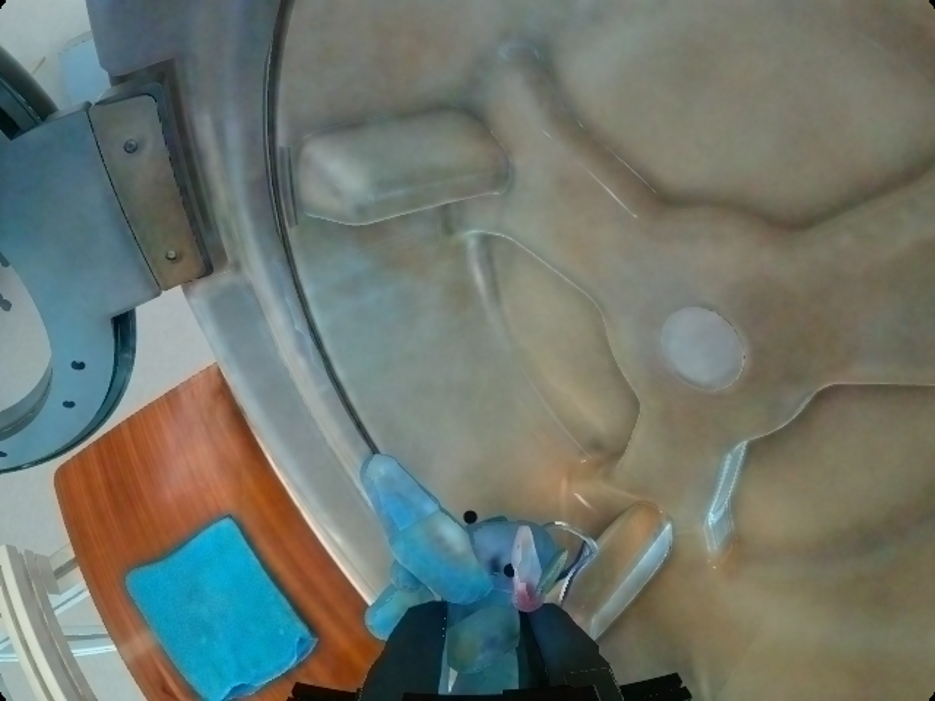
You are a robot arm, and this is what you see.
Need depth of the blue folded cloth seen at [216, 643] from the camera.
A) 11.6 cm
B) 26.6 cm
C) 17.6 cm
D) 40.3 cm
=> C
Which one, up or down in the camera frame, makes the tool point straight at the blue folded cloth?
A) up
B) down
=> B
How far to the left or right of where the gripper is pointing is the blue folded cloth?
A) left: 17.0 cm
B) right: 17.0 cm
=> A
